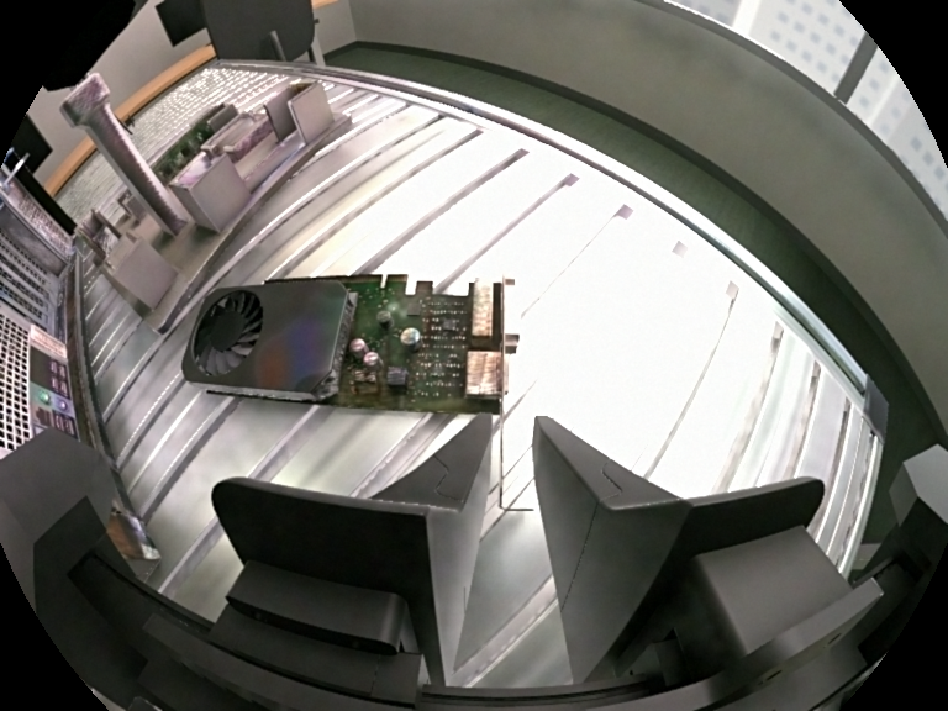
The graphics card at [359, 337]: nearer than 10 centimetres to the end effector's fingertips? yes
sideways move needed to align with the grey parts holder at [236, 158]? 21.5 centimetres to the left
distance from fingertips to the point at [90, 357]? about 31.2 centimetres
